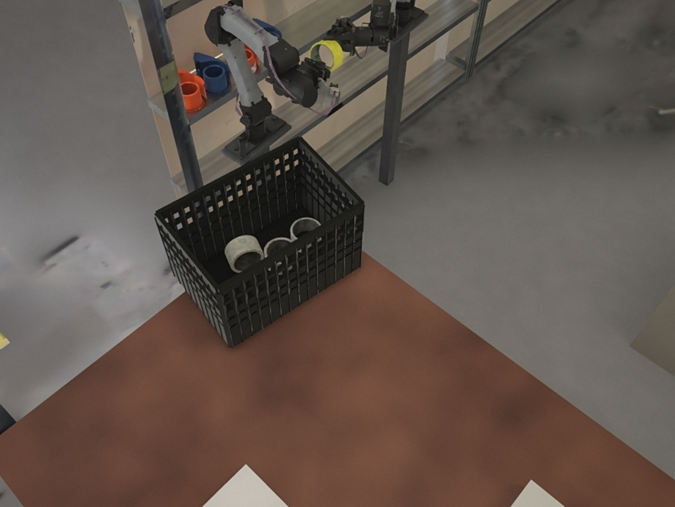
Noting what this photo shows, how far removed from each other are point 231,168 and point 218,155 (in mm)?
88

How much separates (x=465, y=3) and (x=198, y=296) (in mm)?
2270

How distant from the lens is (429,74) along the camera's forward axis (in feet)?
11.546

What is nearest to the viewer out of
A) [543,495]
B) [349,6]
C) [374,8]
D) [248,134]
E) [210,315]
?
[543,495]

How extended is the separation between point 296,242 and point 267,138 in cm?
63.8

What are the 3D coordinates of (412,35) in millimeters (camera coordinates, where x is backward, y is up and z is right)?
(-3058, 1021, 351)

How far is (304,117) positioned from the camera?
2711mm

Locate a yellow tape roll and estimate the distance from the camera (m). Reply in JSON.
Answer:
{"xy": [338, 56], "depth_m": 1.856}

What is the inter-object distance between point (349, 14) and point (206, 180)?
32.88 inches

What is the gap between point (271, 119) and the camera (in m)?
2.119

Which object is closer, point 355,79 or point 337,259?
point 337,259

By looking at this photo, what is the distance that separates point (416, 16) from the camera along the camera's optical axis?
2.466 m

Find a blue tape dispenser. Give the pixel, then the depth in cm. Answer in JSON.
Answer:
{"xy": [215, 80], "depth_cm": 216.0}

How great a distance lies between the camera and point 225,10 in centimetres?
174.6

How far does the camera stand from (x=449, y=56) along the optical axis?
3650mm

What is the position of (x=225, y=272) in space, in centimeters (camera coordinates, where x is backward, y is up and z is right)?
(-182.7, -5.3, -31.5)

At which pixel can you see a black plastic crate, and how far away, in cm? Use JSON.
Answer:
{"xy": [273, 217], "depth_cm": 192.5}

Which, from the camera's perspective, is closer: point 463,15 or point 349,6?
point 349,6

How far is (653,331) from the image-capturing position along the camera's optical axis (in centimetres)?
247.4

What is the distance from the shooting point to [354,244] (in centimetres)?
173.5
